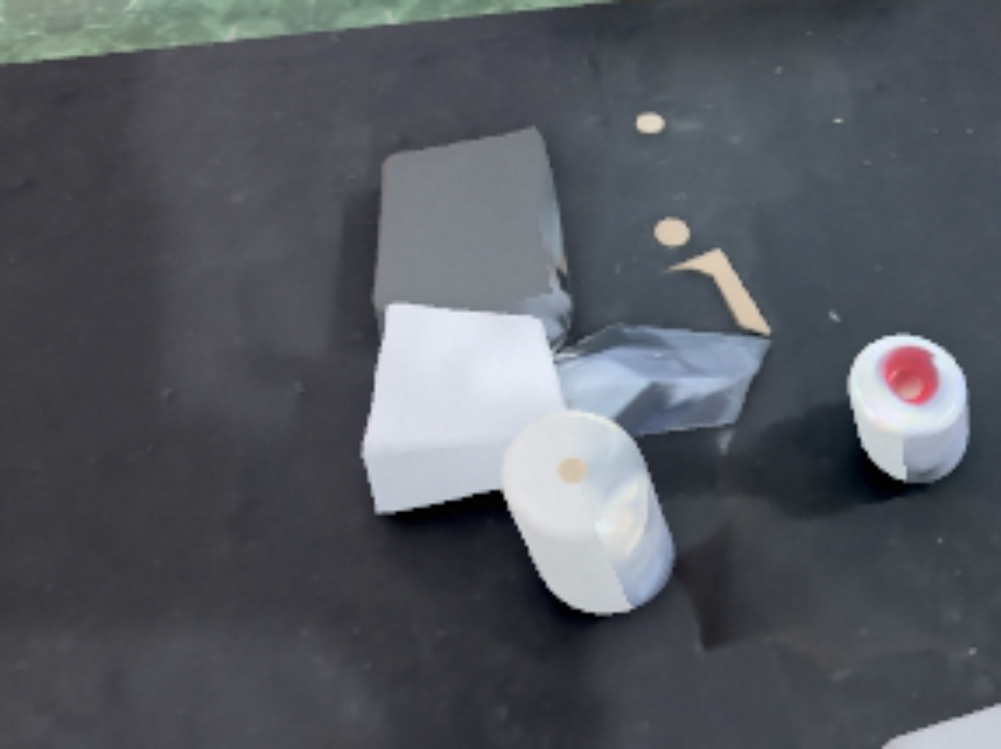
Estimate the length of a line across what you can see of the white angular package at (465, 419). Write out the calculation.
Actual size ≈ 8.5 cm
Endpoints: (458, 496), (476, 312)
Apparent size = sqrt((476 - 458)^2 + (496 - 312)^2) = 185 px
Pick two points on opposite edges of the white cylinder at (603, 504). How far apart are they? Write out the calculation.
Actual size ≈ 5.7 cm
Endpoints: (525, 541), (650, 483)
Apparent size = sqrt((650 - 525)^2 + (541 - 483)^2) = 138 px
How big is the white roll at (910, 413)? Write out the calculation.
Actual size ≈ 7.0 cm
Endpoints: (910, 336), (910, 483)
Apparent size = 483 - 336 = 147 px
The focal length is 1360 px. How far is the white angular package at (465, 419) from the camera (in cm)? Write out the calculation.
Distance = focal length * actual size / apparent size = 1360 * 8.5 / 185 = 62.5 cm
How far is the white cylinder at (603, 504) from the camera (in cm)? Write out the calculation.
Distance = focal length * actual size / apparent size = 1360 * 5.7 / 138 = 56.2 cm
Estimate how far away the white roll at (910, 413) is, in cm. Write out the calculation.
Distance = focal length * actual size / apparent size = 1360 * 7.0 / 147 = 64.8 cm
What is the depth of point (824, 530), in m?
0.631
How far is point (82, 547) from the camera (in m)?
0.614
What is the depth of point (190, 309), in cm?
68.0
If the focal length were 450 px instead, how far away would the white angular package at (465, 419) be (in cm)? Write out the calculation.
Distance = focal length * actual size / apparent size = 450 * 8.5 / 185 = 20.7 cm
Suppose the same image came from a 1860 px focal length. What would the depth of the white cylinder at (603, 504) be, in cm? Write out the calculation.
Distance = focal length * actual size / apparent size = 1860 * 5.7 / 138 = 76.8 cm
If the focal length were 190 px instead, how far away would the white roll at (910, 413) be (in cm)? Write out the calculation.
Distance = focal length * actual size / apparent size = 190 * 7.0 / 147 = 9.0 cm
